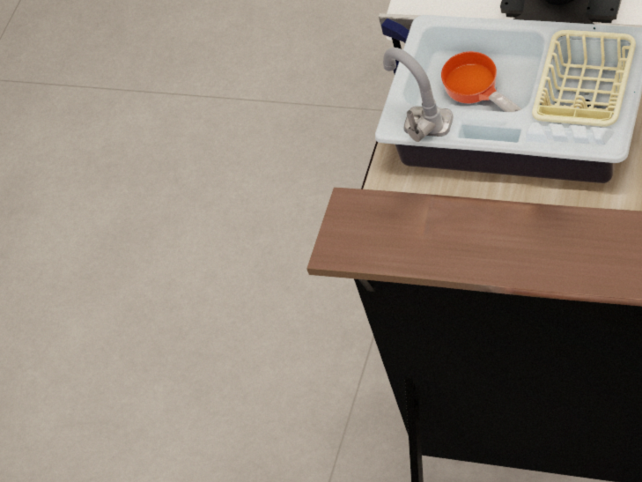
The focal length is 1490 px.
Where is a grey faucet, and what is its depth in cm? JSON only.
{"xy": [431, 117], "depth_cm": 226.6}
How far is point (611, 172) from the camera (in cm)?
227.2
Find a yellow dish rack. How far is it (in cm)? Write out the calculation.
Location: (599, 119)
Edge pixels: (543, 67), (625, 87)
Apparent size = sqrt((625 - 543)^2 + (87 - 67)^2) = 84 px
Physical size: about 13.6 cm
Depth = focal length * physical size / apparent size = 1490 * 13.6 / 84 = 241.2 cm
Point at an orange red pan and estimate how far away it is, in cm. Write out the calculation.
Location: (468, 71)
Edge pixels: (456, 101), (495, 77)
Apparent size = sqrt((495 - 456)^2 + (101 - 77)^2) = 46 px
Physical size: about 7.3 cm
Depth = focal length * physical size / apparent size = 1490 * 7.3 / 46 = 236.5 cm
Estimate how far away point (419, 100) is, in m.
2.428
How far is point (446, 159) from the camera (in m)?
2.332
